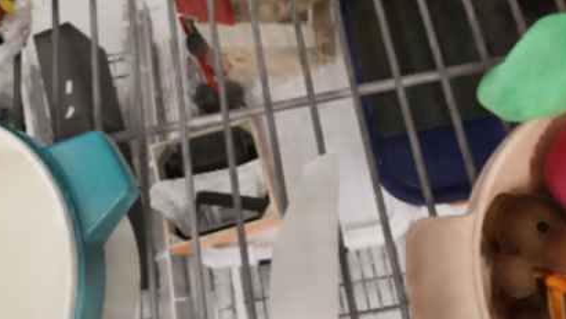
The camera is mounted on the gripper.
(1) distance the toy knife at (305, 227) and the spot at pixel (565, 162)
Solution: 0.096m or so.
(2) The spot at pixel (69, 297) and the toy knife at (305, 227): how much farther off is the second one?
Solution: It's 0.051m farther away.
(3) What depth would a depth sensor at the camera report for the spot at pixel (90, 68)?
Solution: 0.805m or so.
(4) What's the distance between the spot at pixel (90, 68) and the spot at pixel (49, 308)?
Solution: I'd say 0.680m.
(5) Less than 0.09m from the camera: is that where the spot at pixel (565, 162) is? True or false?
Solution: False.
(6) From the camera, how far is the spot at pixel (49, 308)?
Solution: It's 0.203m away.
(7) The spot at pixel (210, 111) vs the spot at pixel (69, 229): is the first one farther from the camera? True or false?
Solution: True.
